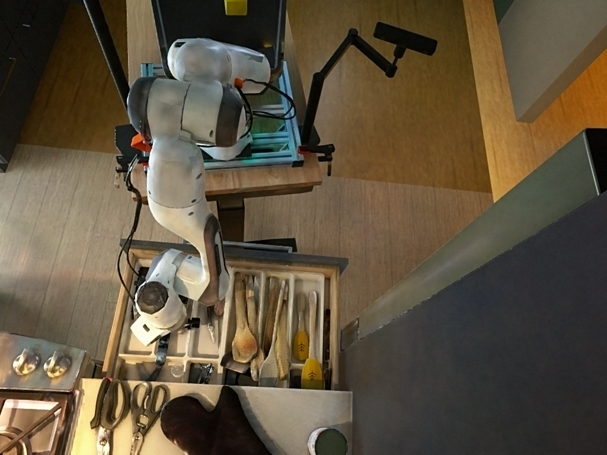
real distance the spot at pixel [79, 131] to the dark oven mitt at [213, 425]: 1.93 meters
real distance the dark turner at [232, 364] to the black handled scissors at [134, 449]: 0.30 meters
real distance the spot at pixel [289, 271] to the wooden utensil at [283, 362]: 0.27 meters
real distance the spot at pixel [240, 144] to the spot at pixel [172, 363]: 0.68 meters
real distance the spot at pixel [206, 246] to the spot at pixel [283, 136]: 0.67 meters
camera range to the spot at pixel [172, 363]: 1.21 meters
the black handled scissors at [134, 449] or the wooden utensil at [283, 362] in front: the black handled scissors
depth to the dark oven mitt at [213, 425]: 0.99 meters
